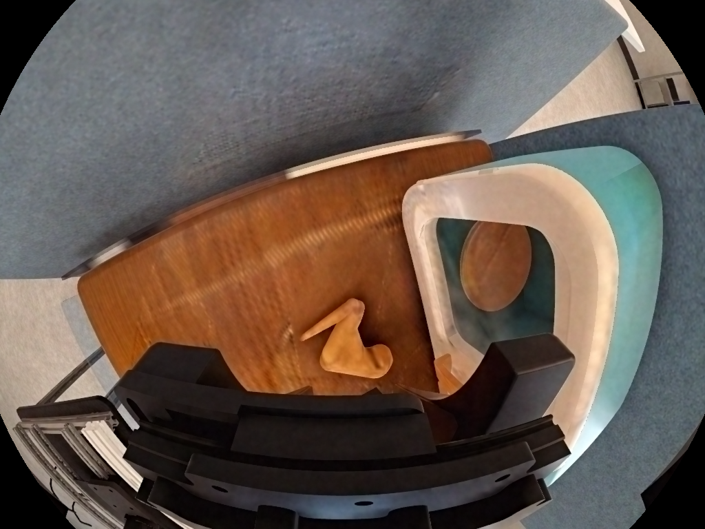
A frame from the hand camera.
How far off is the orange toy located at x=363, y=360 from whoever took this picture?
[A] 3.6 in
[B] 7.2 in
B

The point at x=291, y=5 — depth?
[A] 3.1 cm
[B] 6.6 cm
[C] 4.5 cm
B

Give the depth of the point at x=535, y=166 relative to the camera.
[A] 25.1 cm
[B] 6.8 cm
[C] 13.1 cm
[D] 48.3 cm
B

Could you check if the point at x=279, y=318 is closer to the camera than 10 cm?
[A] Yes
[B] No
B

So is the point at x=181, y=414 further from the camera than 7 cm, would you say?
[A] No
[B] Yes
A

